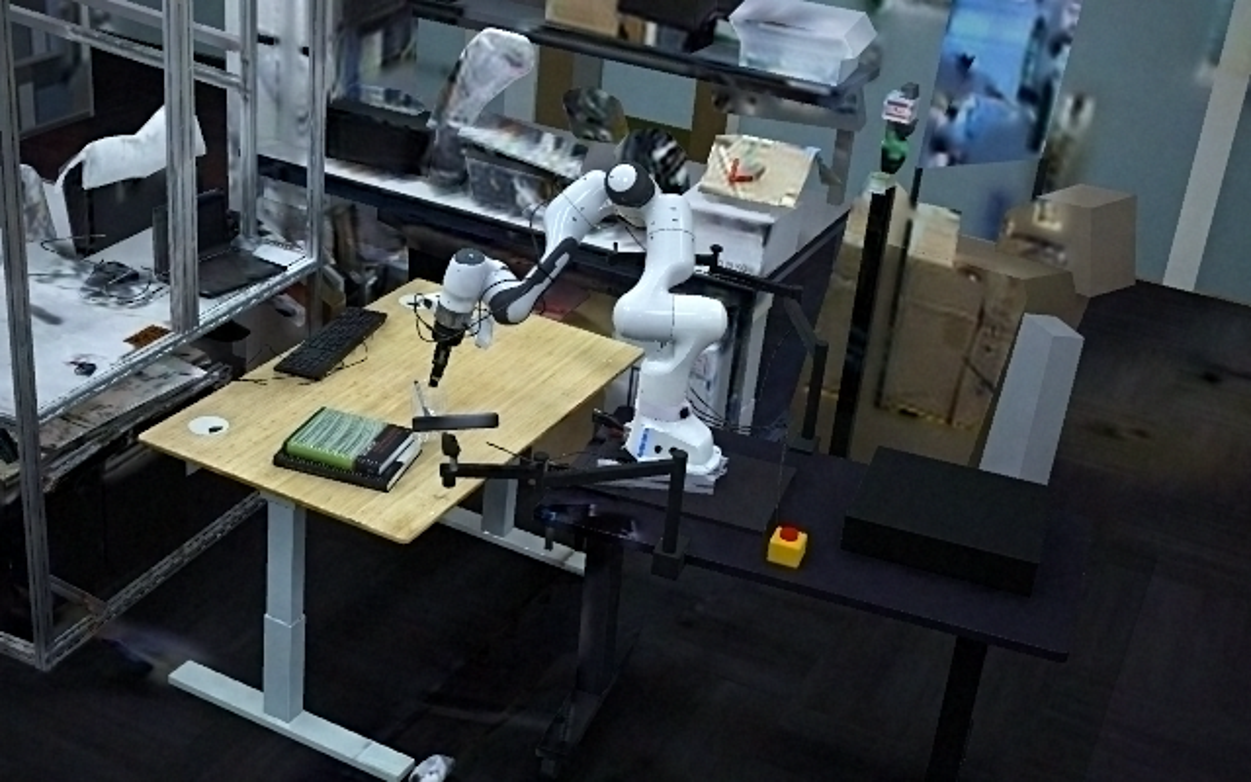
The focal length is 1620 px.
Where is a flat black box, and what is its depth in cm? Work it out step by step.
Pixel: (999, 528)
Endpoints: (854, 495), (1043, 542)
Size in the image = √((1043 − 854)² + (542 − 495)²) = 195 px
Physical size ≈ 41.9 cm
Distance from the camera = focal length × physical size ÷ size in the image = 1620 × 41.9 ÷ 195 = 348.1 cm
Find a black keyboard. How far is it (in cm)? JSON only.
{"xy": [329, 345], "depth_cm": 427.3}
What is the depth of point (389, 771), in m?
3.884
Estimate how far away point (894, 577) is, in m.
3.500
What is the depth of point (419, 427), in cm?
326.7
